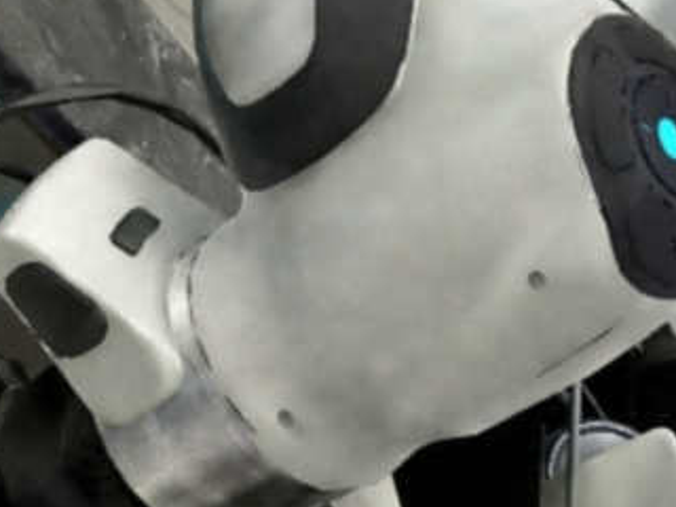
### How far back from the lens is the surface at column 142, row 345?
48.9 cm

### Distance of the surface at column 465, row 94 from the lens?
44.7 cm

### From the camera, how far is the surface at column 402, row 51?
46.5 cm

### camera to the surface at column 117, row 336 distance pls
49.2 cm

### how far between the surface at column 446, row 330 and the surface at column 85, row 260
11.2 cm

